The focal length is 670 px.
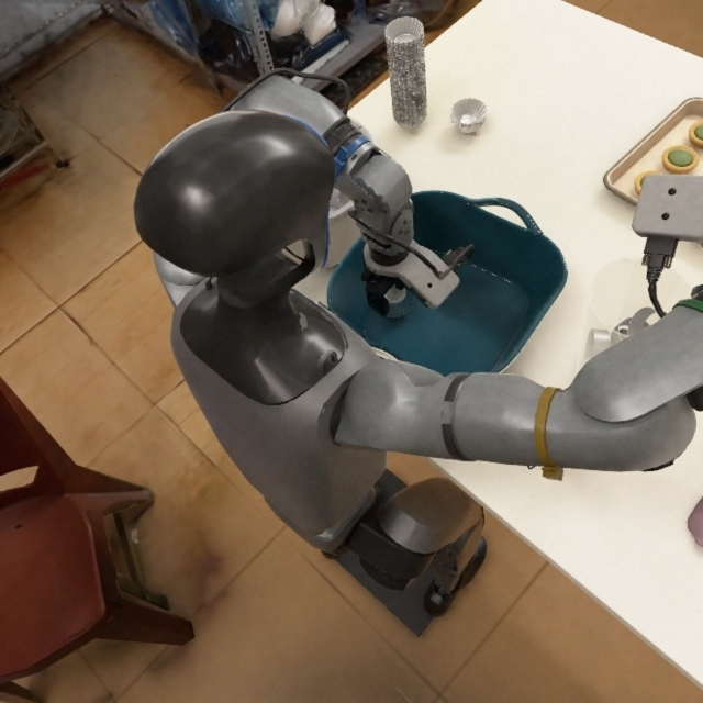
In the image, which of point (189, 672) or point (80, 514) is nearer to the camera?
point (80, 514)

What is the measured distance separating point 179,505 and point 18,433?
1.785ft

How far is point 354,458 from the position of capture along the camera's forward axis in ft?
2.06

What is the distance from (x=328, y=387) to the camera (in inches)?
21.47

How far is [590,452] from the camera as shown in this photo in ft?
1.39

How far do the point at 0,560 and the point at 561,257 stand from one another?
1164 millimetres

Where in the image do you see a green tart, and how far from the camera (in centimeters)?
(683, 158), 94.9 centimeters

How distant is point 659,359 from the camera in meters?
0.41

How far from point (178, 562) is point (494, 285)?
1.10 metres

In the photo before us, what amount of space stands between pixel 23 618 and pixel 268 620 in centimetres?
51.6

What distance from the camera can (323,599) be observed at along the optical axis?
1.52 metres

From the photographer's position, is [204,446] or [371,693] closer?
[371,693]

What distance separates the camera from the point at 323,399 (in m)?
0.54

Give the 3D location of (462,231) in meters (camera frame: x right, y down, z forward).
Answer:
(0.151, -0.163, 0.907)

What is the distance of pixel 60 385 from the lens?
74.45 inches

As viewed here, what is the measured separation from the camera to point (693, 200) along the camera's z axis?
20.16 inches

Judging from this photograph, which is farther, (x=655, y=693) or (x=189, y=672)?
(x=189, y=672)

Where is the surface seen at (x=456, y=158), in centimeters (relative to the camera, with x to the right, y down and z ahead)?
(16.2, -29.8, 103.1)
